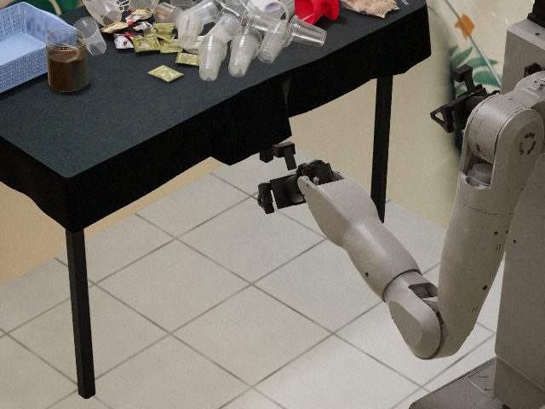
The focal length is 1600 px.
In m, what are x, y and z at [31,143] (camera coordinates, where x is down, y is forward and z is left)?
(-0.132, 3.473, 0.524)

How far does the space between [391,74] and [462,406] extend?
94.5 cm

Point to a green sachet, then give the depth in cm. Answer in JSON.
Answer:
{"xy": [172, 75], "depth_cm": 370.5}

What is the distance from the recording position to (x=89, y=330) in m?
3.74

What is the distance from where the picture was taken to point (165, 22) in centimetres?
387.9

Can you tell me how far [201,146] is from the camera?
365.9cm

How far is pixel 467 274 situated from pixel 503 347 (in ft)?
1.48

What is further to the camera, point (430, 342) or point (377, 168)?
point (377, 168)

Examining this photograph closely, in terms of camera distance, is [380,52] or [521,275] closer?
[521,275]

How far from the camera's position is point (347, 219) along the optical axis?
3204 millimetres

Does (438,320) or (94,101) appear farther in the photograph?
(94,101)

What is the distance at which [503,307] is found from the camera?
10.849 ft

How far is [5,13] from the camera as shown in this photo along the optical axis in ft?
12.50

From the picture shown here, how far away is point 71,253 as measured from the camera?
359.5 cm

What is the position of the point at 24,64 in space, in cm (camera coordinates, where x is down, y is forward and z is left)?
(-31.9, 364.6, 56.6)

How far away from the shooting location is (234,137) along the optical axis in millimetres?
3668

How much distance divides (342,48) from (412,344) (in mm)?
1015

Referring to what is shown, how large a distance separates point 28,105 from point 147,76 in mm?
292
